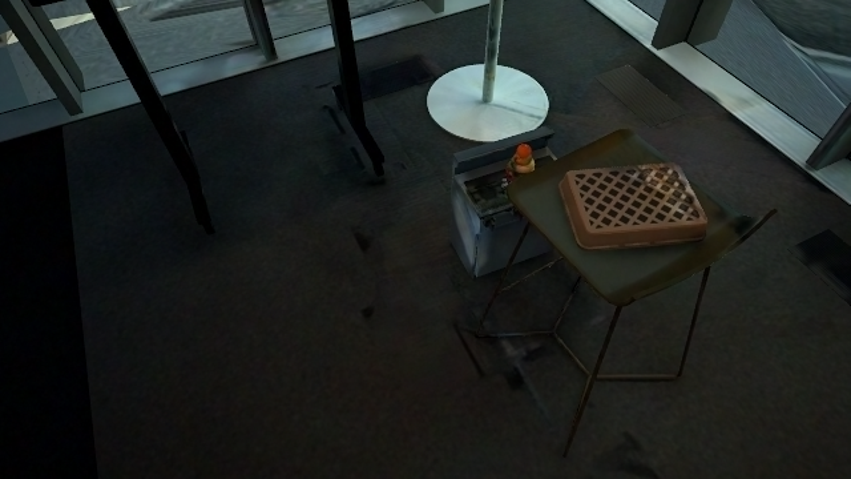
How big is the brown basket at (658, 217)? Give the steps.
Actual size ≈ 29.2 cm
Edges: (565, 212), (697, 201)
Size in the image = √((697 − 565)² + (212 − 201)²) = 132 px
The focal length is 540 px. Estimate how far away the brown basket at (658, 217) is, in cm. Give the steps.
Distance from the camera = focal length × actual size / size in the image = 540 × 29.2 / 132 = 119.5 cm
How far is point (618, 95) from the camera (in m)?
2.66
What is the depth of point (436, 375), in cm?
178.7
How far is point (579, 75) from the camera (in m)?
2.77
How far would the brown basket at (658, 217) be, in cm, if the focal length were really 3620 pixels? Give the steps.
Distance from the camera = focal length × actual size / size in the image = 3620 × 29.2 / 132 = 800.8 cm
